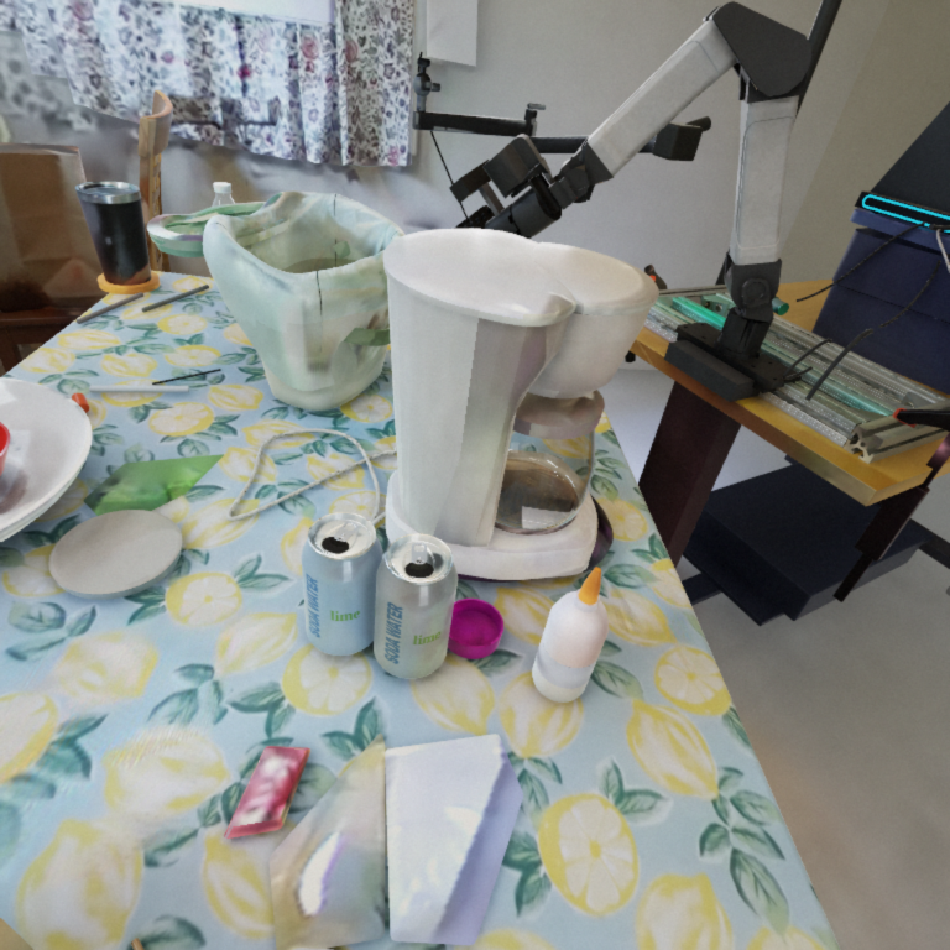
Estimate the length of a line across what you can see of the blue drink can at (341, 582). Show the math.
True size ≈ 12.7 cm
Edges: (341, 512), (341, 655)
Size in the image = 655 - 512 = 143 px
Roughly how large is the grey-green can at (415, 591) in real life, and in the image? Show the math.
True size ≈ 12.6 cm
Edges: (412, 678), (418, 534)
Size in the image = √((418 - 412)² + (678 - 534)²) = 144 px
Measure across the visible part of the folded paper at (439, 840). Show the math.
True size ≈ 8.7 cm
Edges: (387, 842), (509, 838)
Size in the image = √((509 - 387)² + (842 - 838)²) = 122 px
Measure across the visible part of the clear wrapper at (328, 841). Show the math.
True size ≈ 6.9 cm
Edges: (282, 841), (384, 841)
Size in the image = 384 - 282 = 102 px
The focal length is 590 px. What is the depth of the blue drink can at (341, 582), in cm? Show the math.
Distance from the camera = focal length · true size / size in the image = 590 · 12.7 / 143 = 52.4 cm
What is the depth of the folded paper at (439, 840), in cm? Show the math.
Distance from the camera = focal length · true size / size in the image = 590 · 8.7 / 122 = 42.1 cm
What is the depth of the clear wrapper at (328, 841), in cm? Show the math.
Distance from the camera = focal length · true size / size in the image = 590 · 6.9 / 102 = 39.9 cm
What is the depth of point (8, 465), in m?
0.654
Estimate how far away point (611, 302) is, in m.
0.461
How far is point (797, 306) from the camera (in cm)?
127.8
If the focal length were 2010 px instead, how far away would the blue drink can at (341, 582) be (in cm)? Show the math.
Distance from the camera = focal length · true size / size in the image = 2010 · 12.7 / 143 = 178.5 cm
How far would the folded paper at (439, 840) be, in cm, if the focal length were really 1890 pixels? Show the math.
Distance from the camera = focal length · true size / size in the image = 1890 · 8.7 / 122 = 134.8 cm
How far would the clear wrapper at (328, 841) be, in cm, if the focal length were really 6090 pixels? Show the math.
Distance from the camera = focal length · true size / size in the image = 6090 · 6.9 / 102 = 412.0 cm
